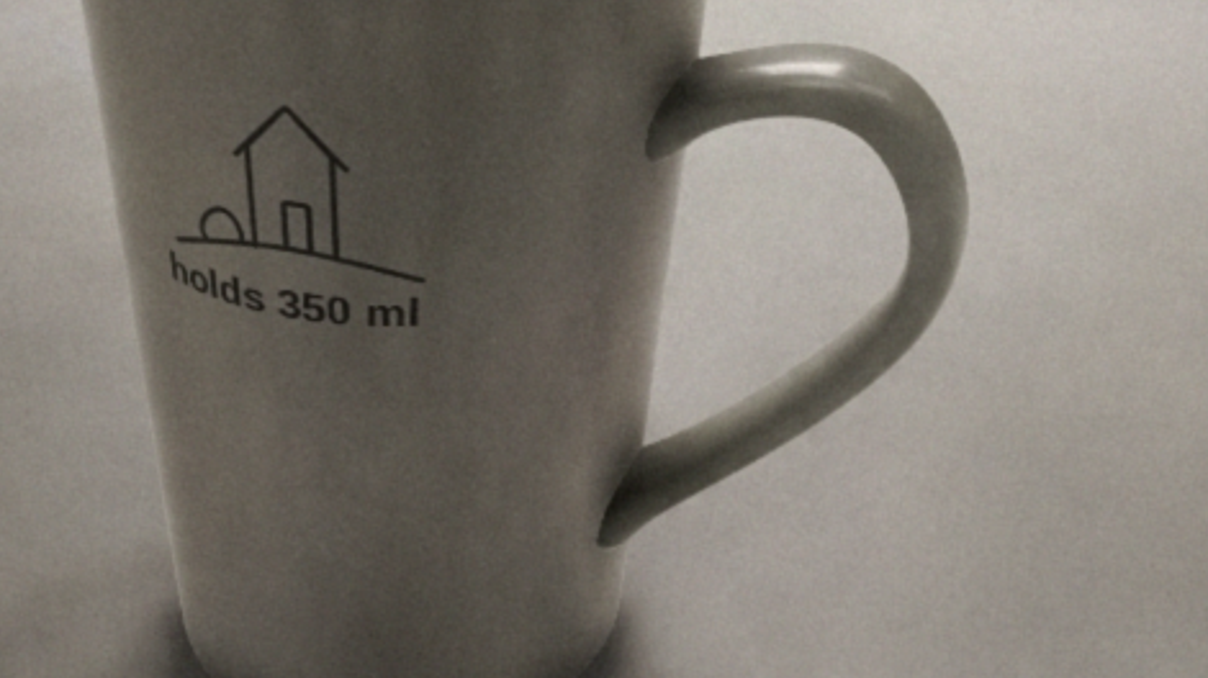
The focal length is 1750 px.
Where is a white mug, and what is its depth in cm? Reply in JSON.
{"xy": [463, 24], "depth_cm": 19.6}
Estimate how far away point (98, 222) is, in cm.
38.1
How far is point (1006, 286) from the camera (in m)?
0.380
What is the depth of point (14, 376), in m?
0.328
